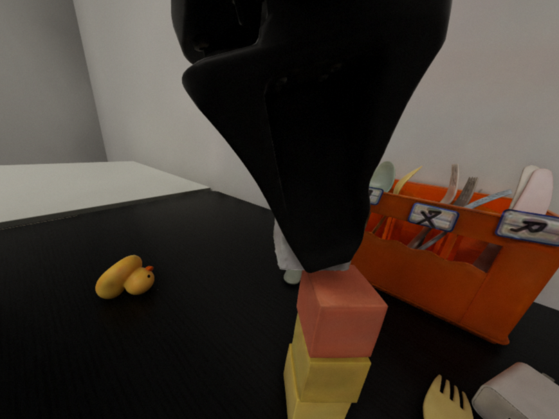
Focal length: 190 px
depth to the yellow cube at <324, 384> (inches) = 4.2
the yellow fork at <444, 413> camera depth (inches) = 5.2
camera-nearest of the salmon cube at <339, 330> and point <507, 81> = salmon cube at <339, 330>
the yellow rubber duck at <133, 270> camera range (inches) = 8.0
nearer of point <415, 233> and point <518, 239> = point <518, 239>
